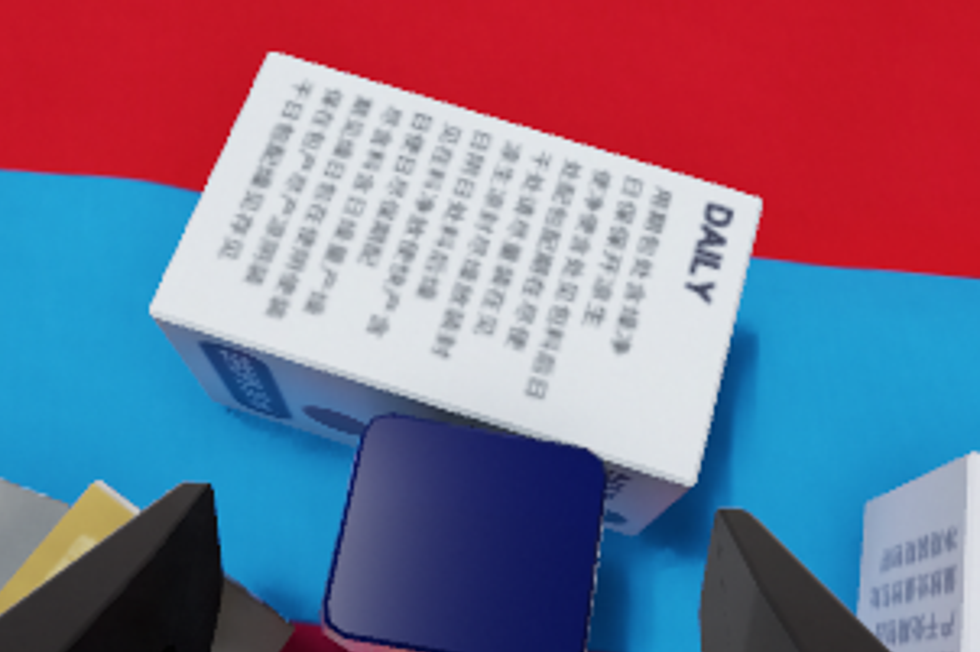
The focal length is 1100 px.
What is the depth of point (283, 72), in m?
0.144
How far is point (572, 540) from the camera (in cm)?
11.5
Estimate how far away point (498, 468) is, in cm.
11.7
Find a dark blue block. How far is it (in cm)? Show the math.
Position in the image: (420, 585)
Opposite edges: (337, 528), (596, 574)
Size in pixels = sqrt((596 - 337)^2 + (574 - 528)^2) = 263 px
True size: about 2.7 cm
Depth = focal length * true size / size in pixels = 1100 * 2.7 / 263 = 11.3 cm
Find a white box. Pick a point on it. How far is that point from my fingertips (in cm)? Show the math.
Where the fingertips would meet: pixel (463, 544), depth: about 10.7 cm
White box: pixel (608, 290), depth: about 13.5 cm
Forward = object depth - fingertip depth = 13.5 - 10.7 = 2.8 cm
Right of the fingertips: about 1.7 cm
Down from the fingertips: about -2.4 cm
Total distance = sqrt(forward^2 + right^2 + down^2) = sqrt(2.8^2 + 1.7^2 + (-2.4)^2) = 4.1 cm
